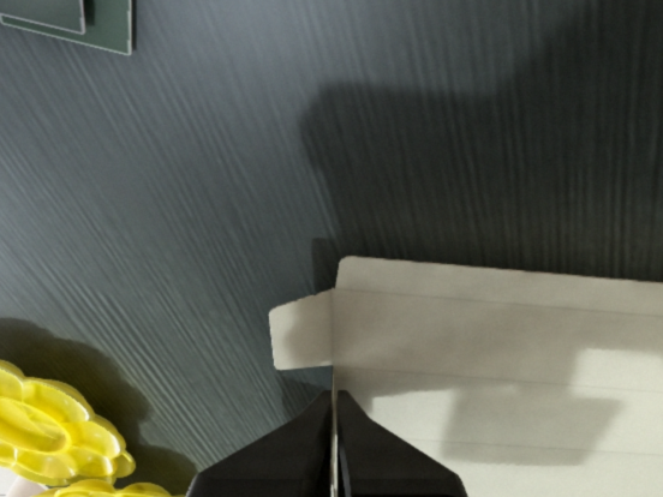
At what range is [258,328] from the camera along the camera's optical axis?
19.0 centimetres

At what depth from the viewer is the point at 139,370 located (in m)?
0.22

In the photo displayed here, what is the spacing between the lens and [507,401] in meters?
0.17

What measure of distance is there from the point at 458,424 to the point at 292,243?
0.08m

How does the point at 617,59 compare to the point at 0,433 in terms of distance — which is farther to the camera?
the point at 0,433

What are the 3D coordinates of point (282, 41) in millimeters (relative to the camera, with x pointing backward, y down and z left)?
(-124, -46, 11)

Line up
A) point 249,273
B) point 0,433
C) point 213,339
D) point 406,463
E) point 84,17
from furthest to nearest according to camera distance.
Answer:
point 0,433, point 213,339, point 249,273, point 84,17, point 406,463

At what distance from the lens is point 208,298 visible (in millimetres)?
184

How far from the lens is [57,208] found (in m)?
0.17

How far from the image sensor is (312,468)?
112 mm

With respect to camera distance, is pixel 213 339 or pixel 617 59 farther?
pixel 213 339

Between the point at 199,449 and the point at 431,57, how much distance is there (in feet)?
0.66

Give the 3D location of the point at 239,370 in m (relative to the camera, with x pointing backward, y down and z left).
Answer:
(-0.207, 0.044, 0.033)

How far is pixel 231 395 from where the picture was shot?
0.718 feet

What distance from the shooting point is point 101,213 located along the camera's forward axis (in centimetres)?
16.7

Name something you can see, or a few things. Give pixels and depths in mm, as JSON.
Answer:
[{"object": "yellow flower palette", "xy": [30, 424], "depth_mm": 239}]

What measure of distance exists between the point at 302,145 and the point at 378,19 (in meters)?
0.04

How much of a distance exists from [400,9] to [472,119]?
30mm
